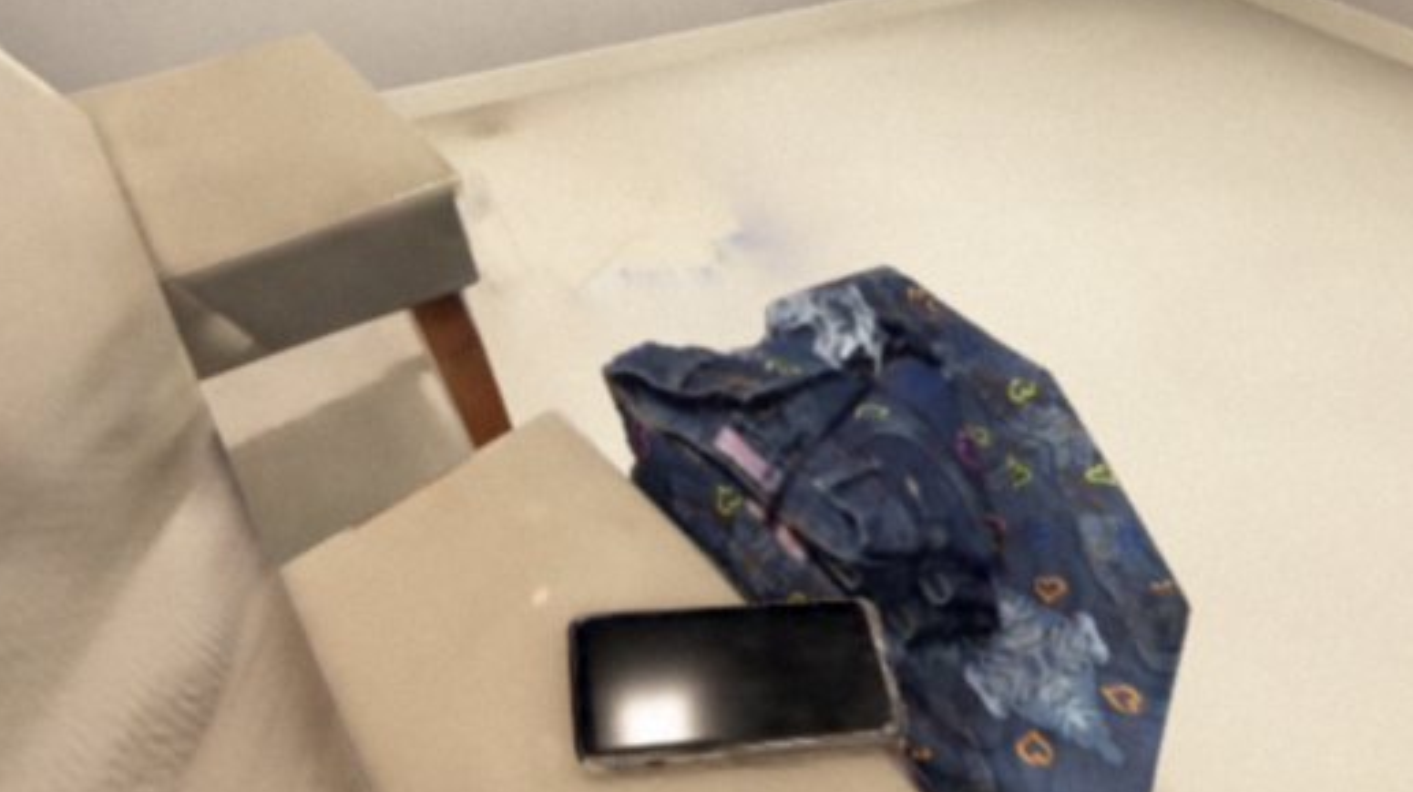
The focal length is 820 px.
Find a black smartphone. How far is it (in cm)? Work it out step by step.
Pixel: (793, 662)
Endpoints: (571, 694), (893, 671)
Apparent size = sqrt((893 - 571)^2 + (694 - 671)^2) = 323 px
Real size ≈ 15.5 cm
Distance from the camera = focal length * real size / apparent size = 820 * 15.5 / 323 = 39.3 cm
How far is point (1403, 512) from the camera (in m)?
1.111
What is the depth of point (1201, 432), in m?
1.217
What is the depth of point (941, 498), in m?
0.695
